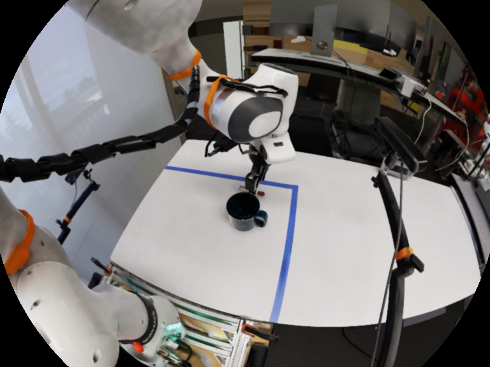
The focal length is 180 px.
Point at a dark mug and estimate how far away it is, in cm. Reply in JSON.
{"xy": [238, 211], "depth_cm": 61.3}
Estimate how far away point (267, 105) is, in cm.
24.8
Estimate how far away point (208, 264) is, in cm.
49.7
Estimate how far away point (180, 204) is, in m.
0.656
